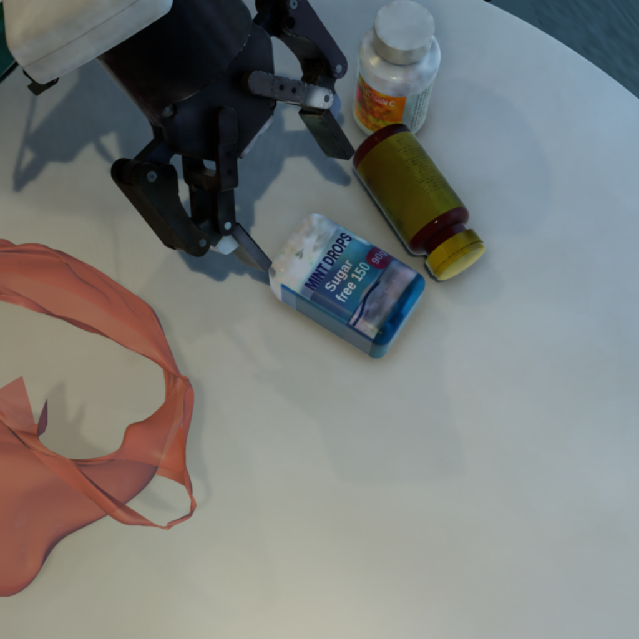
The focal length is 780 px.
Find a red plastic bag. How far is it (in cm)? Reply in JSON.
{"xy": [60, 490], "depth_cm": 44.9}
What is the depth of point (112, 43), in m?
0.293
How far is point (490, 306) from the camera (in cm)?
54.4
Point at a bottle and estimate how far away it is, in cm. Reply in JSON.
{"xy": [402, 166], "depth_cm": 52.4}
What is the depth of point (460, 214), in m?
0.518
